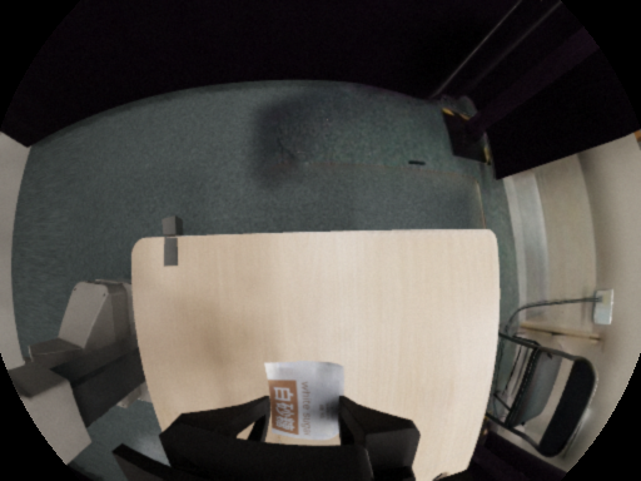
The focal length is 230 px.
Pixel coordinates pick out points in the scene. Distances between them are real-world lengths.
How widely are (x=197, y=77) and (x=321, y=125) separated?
0.705 metres

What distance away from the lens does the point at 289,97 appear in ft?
3.602

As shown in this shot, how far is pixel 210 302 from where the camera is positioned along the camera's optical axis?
0.871 feet

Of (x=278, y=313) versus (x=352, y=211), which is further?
(x=352, y=211)

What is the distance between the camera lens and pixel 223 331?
0.864ft

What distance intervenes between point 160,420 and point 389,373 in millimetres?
363

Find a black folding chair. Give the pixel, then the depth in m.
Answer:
[526, 398], 0.606 m

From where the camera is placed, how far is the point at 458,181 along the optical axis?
1.196 metres

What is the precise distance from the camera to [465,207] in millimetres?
1180

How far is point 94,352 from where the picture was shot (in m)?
0.381

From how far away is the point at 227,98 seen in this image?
104.6 cm

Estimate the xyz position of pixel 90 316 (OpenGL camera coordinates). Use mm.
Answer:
(-752, -248, -471)

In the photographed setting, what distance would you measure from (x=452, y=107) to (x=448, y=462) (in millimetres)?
1858

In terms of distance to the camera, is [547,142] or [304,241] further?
[547,142]

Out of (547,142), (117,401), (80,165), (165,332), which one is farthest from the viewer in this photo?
(80,165)

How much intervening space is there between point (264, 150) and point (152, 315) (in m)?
0.953

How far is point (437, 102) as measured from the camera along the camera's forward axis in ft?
4.146

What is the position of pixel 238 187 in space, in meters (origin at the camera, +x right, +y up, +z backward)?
(-0.373, 0.242, -1.002)
